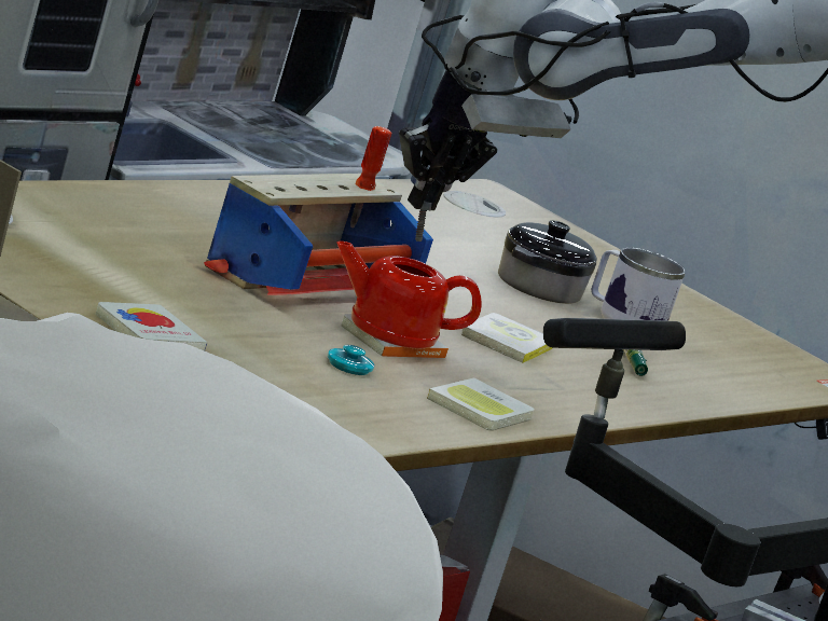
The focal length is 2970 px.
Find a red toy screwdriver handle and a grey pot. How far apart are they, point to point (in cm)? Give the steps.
Red toy screwdriver handle: at (369, 160), depth ≈ 370.2 cm
Grey pot: at (524, 265), depth ≈ 391.8 cm
Difference in the image plane ≈ 23.9 cm
Depth difference = 391.8 − 370.2 = 21.6 cm
Straight-line distance = √(difference in the image plane² + depth difference²) = √(23.9² + 21.6²) = 32.2 cm
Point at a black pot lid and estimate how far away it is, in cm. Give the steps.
Pixel: (540, 236)
Edges: (513, 226), (595, 254)
Apparent size = √((595 − 513)² + (254 − 226)²) = 87 px
Physical size ≈ 11.5 cm
Distance from the camera = focal length × physical size ÷ apparent size = 2970 × 11.5 ÷ 87 = 392.6 cm
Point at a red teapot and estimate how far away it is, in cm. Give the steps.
Pixel: (385, 304)
Edges: (353, 289), (476, 320)
Apparent size = √((476 − 353)² + (320 − 289)²) = 127 px
Physical size ≈ 15.3 cm
Distance from the camera = focal length × physical size ÷ apparent size = 2970 × 15.3 ÷ 127 = 357.8 cm
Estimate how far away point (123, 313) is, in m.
3.34
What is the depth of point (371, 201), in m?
3.70
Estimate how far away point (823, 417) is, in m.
3.88
